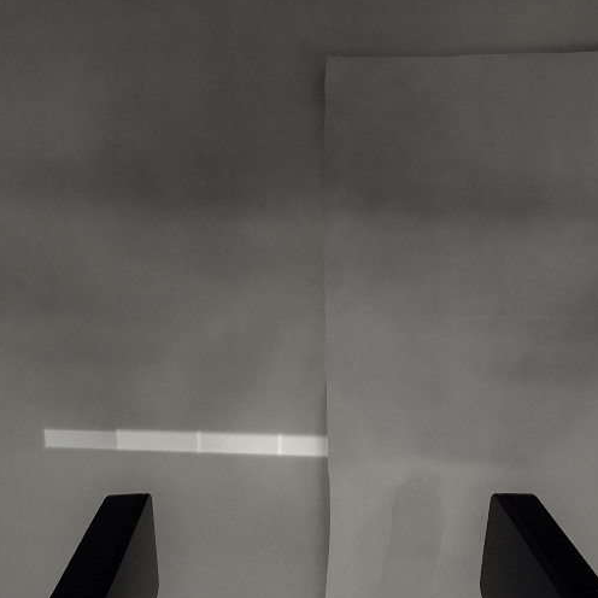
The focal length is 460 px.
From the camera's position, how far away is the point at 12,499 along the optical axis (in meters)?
0.101

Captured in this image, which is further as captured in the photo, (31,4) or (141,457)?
(141,457)

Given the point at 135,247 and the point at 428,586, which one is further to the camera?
the point at 428,586

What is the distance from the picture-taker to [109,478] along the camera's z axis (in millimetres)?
100

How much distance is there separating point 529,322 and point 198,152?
69mm

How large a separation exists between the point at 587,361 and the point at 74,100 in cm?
10.6

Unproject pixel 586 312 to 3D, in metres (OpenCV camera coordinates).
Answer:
(0.054, 0.002, 0.087)

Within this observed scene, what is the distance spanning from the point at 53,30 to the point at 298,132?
4.5 centimetres

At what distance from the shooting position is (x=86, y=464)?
0.324ft

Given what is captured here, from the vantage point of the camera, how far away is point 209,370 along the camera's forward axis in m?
0.093

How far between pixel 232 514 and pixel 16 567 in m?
0.052

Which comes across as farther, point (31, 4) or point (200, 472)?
point (200, 472)

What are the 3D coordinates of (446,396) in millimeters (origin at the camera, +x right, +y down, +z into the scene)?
(29, 19, 94)

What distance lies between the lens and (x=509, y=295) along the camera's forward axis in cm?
8.7

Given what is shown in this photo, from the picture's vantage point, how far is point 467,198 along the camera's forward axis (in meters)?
0.082

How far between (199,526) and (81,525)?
1.04 inches

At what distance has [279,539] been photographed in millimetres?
105

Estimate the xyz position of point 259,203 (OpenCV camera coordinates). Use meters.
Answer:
(-0.007, -0.018, 0.083)

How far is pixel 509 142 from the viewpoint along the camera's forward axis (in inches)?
3.12

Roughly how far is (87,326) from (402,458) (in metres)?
0.070

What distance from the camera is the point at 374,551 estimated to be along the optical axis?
4.14 inches
